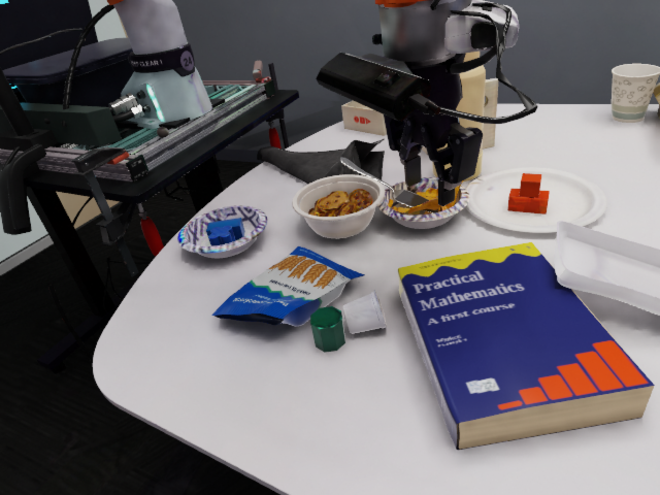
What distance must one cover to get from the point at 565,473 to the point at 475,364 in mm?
116

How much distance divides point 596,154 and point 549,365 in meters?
0.617

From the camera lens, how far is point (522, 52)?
2034mm

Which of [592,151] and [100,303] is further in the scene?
[100,303]

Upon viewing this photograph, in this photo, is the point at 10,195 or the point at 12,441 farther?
the point at 12,441

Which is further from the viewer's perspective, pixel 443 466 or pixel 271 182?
pixel 271 182

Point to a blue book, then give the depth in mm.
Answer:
(482, 322), 504 mm

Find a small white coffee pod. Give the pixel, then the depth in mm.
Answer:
(359,309), 559 mm

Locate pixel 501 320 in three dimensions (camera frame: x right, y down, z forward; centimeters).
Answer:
(18.7, 7.9, 50.2)

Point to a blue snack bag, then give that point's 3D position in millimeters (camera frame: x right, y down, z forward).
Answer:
[301,297], at (-37, 65, 604)

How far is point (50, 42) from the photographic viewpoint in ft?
3.822

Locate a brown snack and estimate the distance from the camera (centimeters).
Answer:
(330, 206), 79.5 centimeters

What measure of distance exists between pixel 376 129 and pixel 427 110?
2.511 ft

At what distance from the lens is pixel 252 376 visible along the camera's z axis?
546mm

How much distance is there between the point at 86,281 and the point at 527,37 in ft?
6.690

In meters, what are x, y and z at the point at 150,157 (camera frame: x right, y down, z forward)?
(-0.342, -0.172, 0.878)

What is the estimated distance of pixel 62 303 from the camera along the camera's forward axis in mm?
2015

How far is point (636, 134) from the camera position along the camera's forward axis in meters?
0.940

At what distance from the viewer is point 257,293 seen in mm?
636

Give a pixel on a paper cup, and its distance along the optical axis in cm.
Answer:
[625,97], 95.9 cm

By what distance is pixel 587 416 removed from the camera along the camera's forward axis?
16.81 inches

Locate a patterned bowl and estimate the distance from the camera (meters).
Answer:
(194,237), 0.809 meters

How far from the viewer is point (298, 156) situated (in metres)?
1.052
